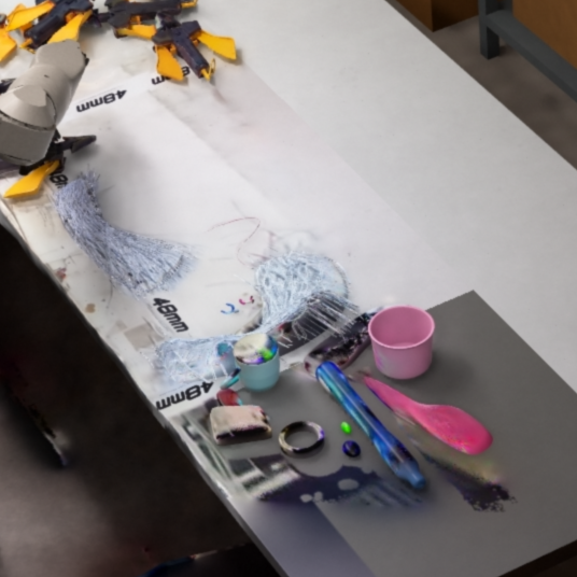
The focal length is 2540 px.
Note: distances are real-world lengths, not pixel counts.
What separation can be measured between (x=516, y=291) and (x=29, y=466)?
129.4 cm

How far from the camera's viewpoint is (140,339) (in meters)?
4.293

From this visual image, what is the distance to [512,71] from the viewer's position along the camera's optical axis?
6.083m

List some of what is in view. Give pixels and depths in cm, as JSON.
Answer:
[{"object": "toy", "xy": [56, 18], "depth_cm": 496.5}, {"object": "pink tub", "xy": [408, 324], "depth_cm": 419.6}]

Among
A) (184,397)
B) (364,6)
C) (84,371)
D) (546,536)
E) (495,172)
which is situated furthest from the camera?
(84,371)

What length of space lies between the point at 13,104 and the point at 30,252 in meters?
0.439

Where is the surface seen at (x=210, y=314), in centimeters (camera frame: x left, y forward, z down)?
(13.3, 432.8, 4.5)

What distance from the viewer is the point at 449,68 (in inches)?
190.27

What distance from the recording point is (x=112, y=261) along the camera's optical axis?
444.9cm

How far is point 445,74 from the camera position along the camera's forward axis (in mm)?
4818

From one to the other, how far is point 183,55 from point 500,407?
1.162 metres

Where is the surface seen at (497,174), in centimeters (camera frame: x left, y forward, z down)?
(-37.6, 456.3, -20.4)

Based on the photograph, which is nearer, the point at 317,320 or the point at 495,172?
the point at 317,320

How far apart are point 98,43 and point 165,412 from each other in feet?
3.637

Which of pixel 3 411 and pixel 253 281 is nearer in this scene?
pixel 253 281

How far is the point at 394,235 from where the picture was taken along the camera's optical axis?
445.4cm

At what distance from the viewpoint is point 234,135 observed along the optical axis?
15.500ft

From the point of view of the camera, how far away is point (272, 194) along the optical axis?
457.5 centimetres
